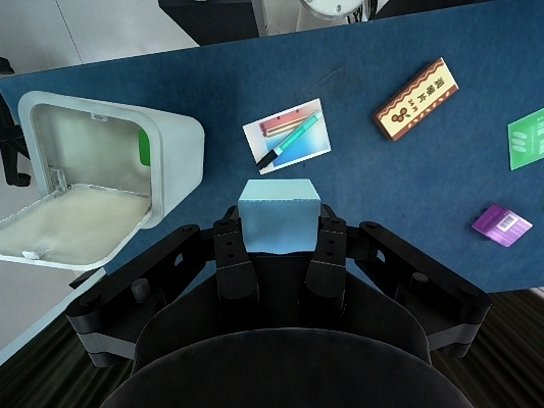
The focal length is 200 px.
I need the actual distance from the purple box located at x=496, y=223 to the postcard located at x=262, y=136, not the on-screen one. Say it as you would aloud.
fifty centimetres
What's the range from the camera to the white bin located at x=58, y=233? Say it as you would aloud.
twenty-one centimetres
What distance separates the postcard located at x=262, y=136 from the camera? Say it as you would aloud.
thirty-seven centimetres
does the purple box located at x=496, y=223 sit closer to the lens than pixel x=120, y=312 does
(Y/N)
N
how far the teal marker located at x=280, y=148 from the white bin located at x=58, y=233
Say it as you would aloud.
thirty centimetres
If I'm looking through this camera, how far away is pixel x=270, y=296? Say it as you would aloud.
seven centimetres
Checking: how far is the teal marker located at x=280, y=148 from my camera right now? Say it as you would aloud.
thirty-six centimetres
